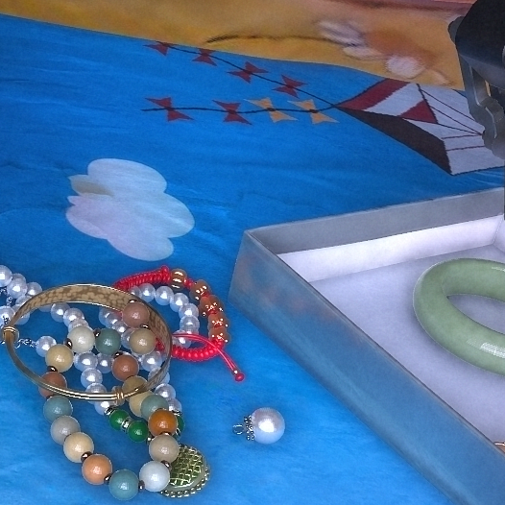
**Grasp planning: width of the pearl earring?**
About 0.6 inches

**Estimate how far the gold bangle at (61, 295) lies from the pearl earring at (272, 428) in the physical scene.**
About 3.9 inches

**How far away from the viewer does the green jade bangle at (490, 343) sit?**
About 23.0 inches

